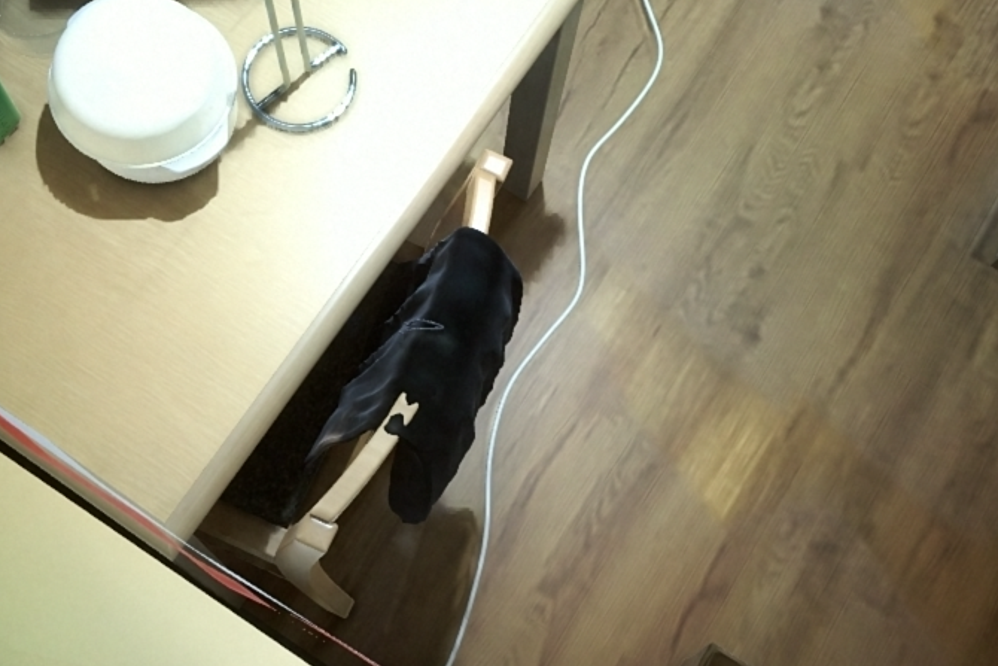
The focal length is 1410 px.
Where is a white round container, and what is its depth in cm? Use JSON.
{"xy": [107, 90], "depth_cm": 147.7}
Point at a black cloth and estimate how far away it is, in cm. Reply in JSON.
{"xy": [437, 368], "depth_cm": 143.4}
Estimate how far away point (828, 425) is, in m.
2.36
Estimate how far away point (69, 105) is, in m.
1.48
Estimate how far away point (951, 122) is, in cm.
257.0
